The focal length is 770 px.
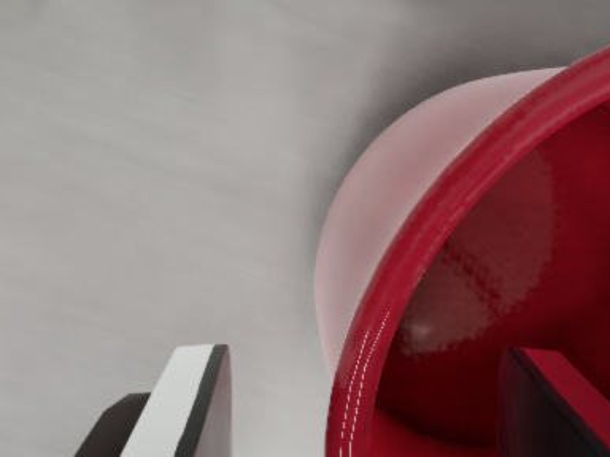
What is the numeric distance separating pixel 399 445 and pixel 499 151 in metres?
0.09

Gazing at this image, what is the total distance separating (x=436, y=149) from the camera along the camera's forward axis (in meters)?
0.11

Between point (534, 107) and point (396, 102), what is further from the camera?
point (396, 102)

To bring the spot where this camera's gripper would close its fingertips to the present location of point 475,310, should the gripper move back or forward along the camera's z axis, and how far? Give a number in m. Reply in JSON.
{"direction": "forward", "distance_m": 0.055}

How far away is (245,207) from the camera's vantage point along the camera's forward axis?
15.7 cm

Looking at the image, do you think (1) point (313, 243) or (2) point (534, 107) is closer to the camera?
(2) point (534, 107)

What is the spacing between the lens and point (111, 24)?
0.15 meters

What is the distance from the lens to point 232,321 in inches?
6.36

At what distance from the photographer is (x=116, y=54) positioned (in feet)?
0.49

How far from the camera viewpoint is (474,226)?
0.16 m

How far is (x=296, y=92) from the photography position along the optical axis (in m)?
0.15

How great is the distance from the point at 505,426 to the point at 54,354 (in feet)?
0.32

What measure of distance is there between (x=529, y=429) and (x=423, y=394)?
76 mm

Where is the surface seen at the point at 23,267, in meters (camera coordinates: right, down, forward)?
(-0.057, 0.008, 0.156)

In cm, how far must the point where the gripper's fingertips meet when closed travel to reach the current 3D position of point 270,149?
6.5

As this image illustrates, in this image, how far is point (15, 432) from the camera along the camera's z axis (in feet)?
0.53

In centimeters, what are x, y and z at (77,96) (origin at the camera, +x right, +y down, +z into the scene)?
(-4.4, -2.6, 15.0)

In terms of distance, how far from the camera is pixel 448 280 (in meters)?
0.16

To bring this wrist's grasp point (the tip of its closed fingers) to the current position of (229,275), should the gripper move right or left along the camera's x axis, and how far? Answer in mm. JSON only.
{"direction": "left", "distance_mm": 23}

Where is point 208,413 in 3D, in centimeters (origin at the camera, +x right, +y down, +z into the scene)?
(-1.0, 1.9, 8.1)

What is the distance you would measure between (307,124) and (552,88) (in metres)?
0.08

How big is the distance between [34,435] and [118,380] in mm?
21

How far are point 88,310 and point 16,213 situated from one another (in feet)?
0.08

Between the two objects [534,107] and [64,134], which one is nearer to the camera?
[534,107]

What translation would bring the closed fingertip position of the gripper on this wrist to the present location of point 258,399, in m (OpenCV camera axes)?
(-0.018, 0.012, 0.059)
